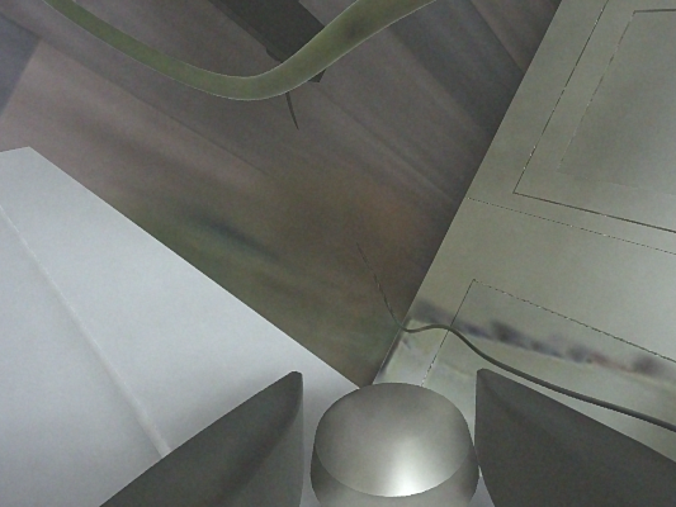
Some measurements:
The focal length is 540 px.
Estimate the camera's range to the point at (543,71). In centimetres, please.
It's roughly 100.6 cm from the lens.
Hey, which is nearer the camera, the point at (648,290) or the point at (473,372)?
It looks like the point at (648,290) is nearer.
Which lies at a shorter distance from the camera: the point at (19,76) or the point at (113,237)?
It looks like the point at (113,237) is nearer.
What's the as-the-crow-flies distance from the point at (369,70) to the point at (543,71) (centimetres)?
Approximately 37.0 cm.
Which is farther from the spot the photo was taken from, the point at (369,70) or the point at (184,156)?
the point at (369,70)
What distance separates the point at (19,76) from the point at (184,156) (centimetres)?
It's about 20.0 cm.
